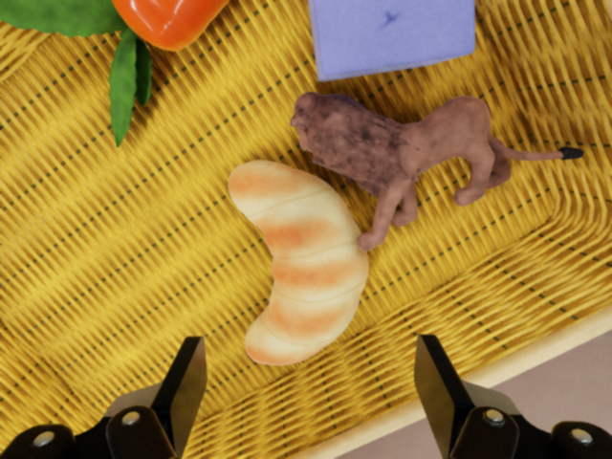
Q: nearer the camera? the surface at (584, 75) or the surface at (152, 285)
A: surface at (584, 75)
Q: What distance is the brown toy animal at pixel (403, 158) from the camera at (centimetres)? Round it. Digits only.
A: 19
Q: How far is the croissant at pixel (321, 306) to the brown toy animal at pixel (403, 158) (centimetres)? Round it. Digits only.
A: 9
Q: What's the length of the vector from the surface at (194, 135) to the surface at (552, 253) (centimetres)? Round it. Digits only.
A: 21
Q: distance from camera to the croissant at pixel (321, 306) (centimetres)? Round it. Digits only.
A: 21
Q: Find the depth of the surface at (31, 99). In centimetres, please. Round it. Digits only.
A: 22
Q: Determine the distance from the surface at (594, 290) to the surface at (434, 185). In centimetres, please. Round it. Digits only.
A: 9
